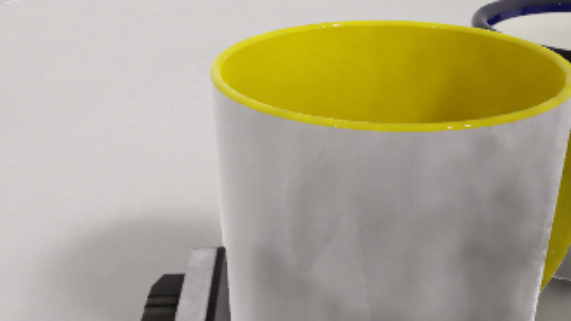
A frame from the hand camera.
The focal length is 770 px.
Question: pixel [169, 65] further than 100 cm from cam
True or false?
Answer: False

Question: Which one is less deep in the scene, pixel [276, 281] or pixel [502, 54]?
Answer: Pixel [276, 281]

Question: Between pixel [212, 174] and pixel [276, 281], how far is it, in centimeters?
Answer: 19.8 cm

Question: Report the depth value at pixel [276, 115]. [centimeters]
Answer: 14.9 cm

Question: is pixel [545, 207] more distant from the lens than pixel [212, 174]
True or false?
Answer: False

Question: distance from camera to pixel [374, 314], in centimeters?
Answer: 15.7 cm

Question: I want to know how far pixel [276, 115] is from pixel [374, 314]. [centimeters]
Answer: 4.6 cm

